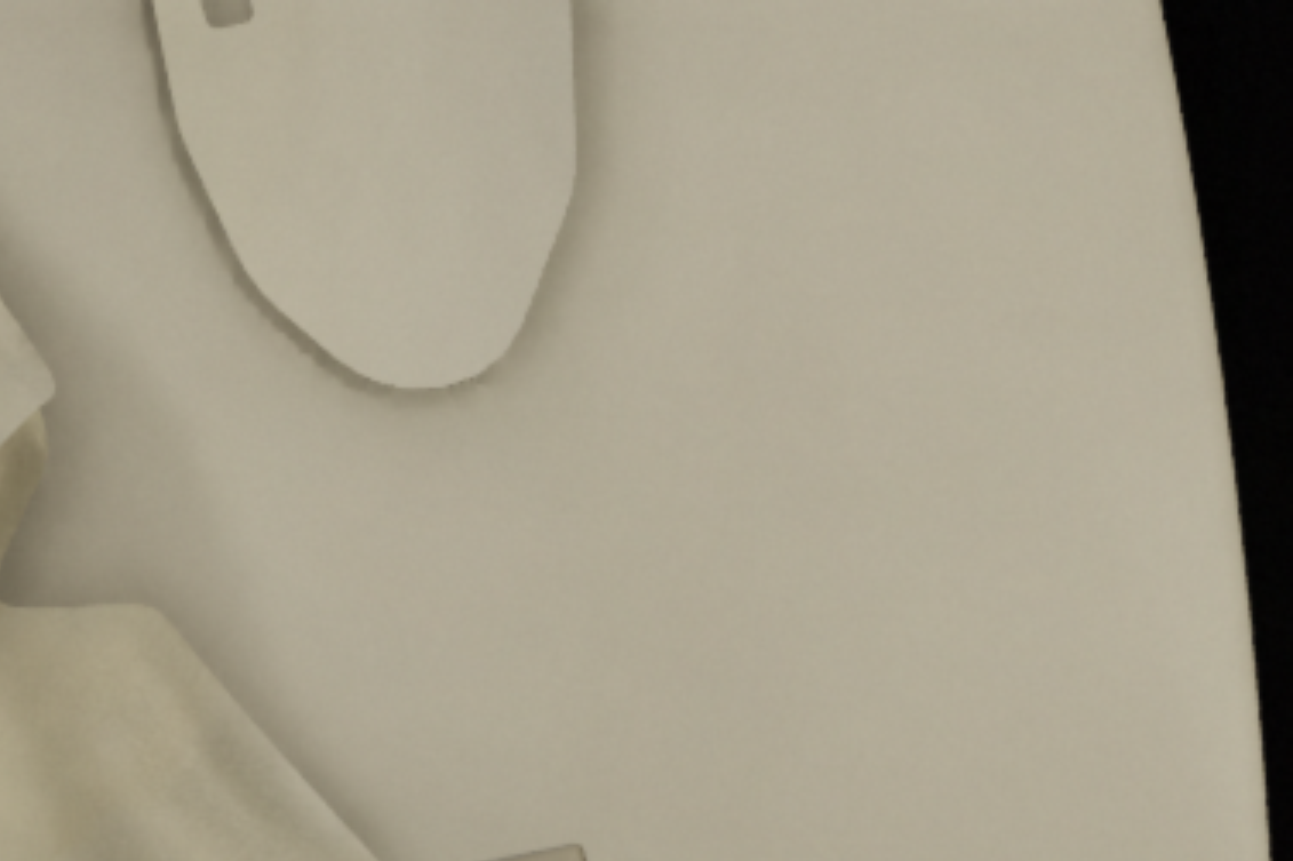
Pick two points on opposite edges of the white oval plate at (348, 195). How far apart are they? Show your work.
Actual size ≈ 5.2 cm
Edges: (209, 195), (571, 195)
Size in the image = 571 - 209 = 362 px
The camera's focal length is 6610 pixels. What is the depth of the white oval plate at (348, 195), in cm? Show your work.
Distance = focal length × actual size / size in the image = 6610 × 5.2 / 362 = 95.0 cm
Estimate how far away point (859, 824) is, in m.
0.93
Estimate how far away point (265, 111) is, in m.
0.95
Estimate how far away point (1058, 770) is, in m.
0.94
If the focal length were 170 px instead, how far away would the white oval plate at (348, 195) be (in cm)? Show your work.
Distance = focal length × actual size / size in the image = 170 × 5.2 / 362 = 2.4 cm
